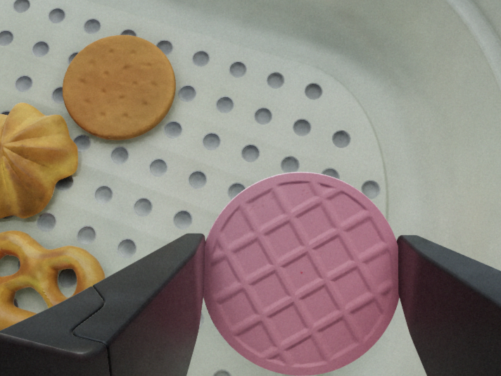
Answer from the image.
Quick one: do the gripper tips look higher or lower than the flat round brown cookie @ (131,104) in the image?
Lower

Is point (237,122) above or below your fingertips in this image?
Above

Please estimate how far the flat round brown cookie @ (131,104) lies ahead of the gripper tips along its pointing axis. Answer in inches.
Approximately 3.3 in

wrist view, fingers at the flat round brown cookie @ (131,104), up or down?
Up

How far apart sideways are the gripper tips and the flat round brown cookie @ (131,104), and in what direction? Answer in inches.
2.3 in left

